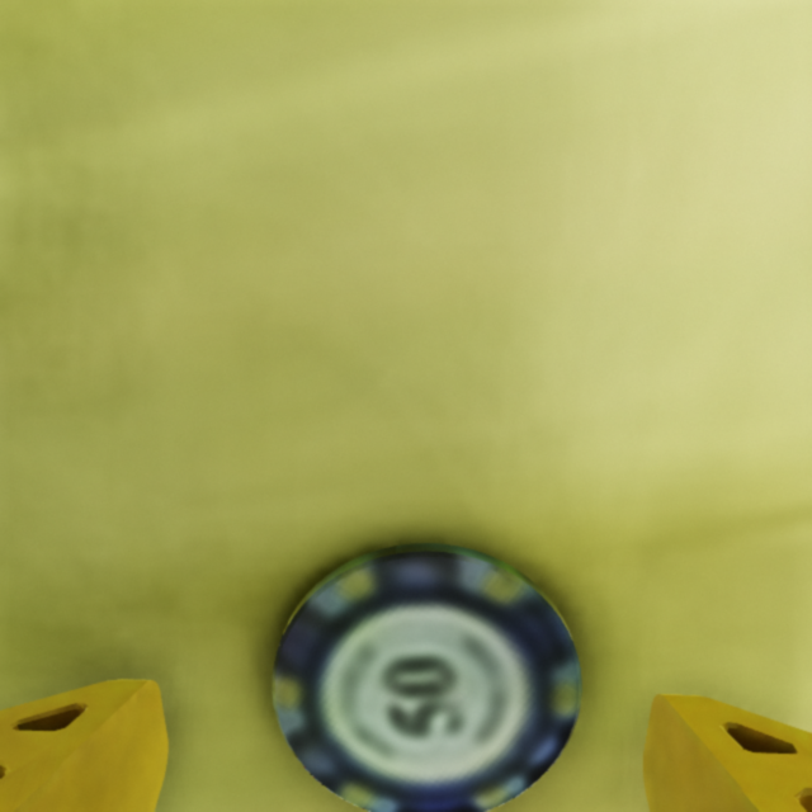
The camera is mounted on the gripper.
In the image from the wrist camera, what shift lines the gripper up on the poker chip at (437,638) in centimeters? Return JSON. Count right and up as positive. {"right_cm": 0.5, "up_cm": 0.6}
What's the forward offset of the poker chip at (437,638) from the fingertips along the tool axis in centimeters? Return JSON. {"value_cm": 0.7}
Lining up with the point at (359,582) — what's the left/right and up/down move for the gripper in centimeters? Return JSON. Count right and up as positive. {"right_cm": -0.5, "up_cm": 1.4}
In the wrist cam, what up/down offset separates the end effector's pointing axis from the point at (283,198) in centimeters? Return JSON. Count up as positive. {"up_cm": 5.8}
